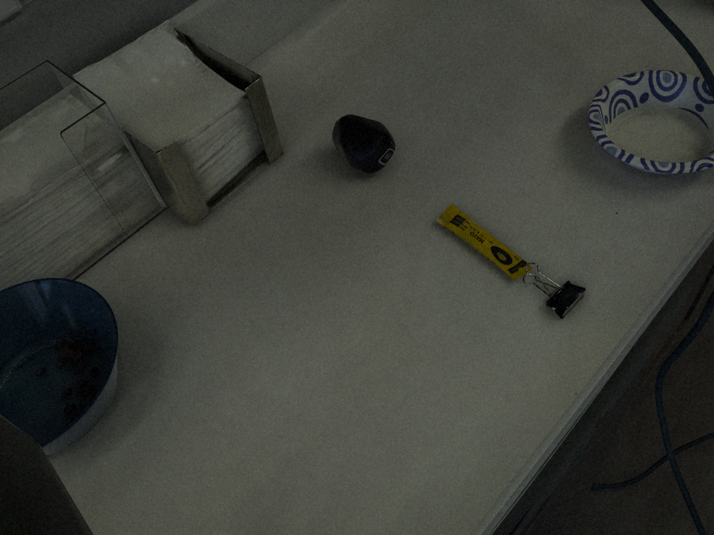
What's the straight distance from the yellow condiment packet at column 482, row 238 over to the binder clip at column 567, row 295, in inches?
~4.0 inches
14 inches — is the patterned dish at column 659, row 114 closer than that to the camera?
no
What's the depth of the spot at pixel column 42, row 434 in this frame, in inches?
~23.3 inches
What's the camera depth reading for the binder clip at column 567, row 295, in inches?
~23.6 inches
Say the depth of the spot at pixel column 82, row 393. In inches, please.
~23.8 inches
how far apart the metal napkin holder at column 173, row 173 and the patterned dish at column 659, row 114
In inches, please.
~20.8 inches
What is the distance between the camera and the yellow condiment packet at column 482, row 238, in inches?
~25.7 inches
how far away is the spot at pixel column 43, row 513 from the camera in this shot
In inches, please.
~3.8 inches
